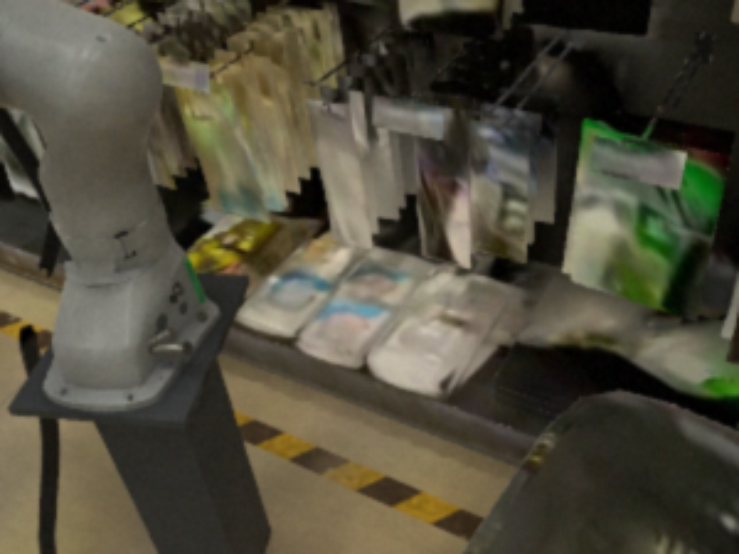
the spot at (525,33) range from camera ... 1159 mm
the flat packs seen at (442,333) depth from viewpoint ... 1357 mm
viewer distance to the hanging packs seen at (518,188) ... 1012 mm
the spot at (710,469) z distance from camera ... 930 mm
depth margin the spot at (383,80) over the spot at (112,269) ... 283 mm
